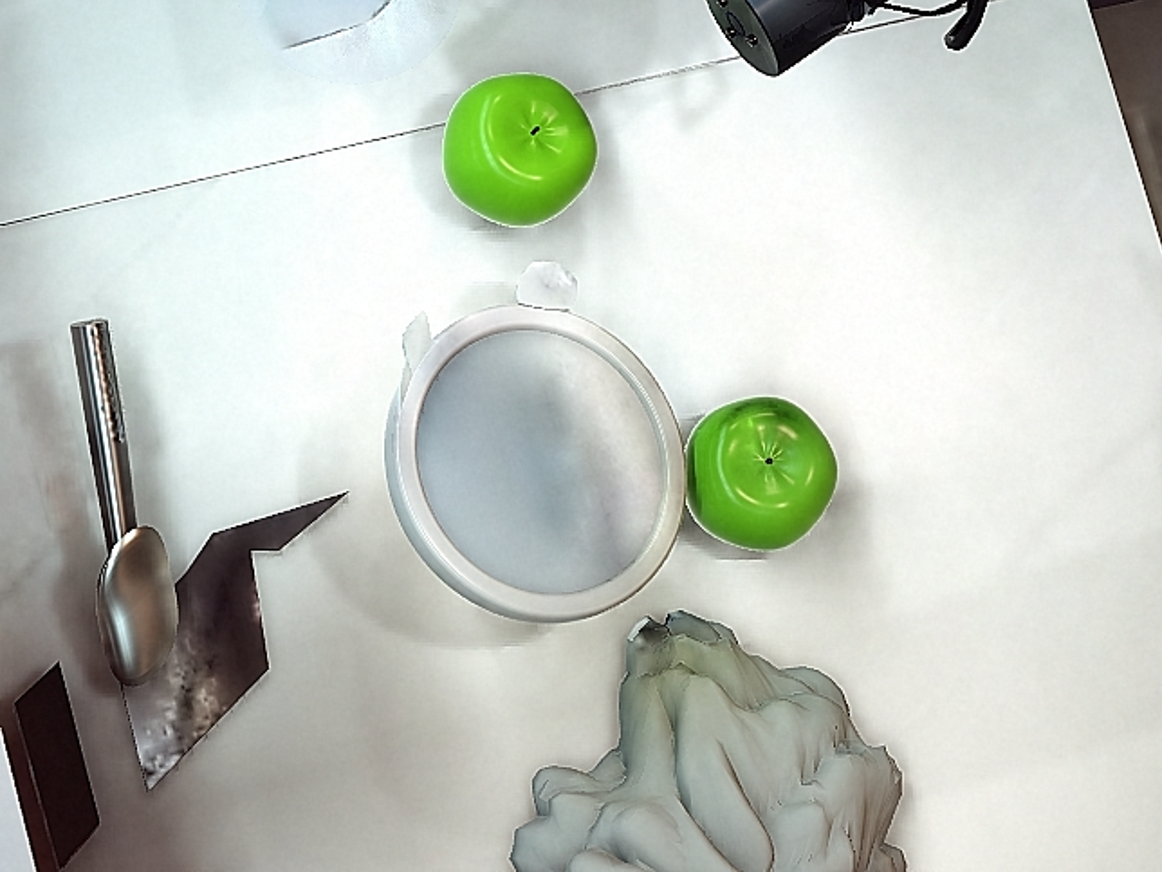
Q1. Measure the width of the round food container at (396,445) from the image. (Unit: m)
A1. 0.16 m

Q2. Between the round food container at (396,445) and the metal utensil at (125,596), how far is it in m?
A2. 0.16 m

